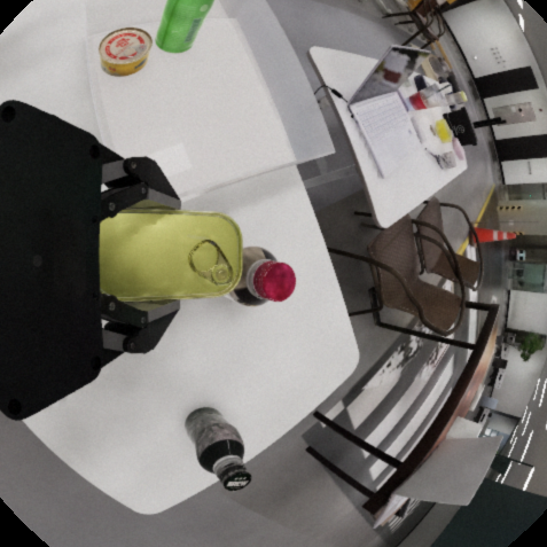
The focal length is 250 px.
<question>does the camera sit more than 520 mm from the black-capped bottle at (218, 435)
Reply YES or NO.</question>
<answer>NO.</answer>
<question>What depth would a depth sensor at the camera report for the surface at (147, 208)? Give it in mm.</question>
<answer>135 mm.</answer>
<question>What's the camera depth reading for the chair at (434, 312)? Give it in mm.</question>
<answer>1130 mm.</answer>
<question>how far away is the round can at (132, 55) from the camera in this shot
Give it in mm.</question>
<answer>196 mm.</answer>
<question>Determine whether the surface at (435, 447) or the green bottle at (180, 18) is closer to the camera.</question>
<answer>The green bottle at (180, 18).</answer>
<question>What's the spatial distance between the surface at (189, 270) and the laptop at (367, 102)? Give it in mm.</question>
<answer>759 mm.</answer>
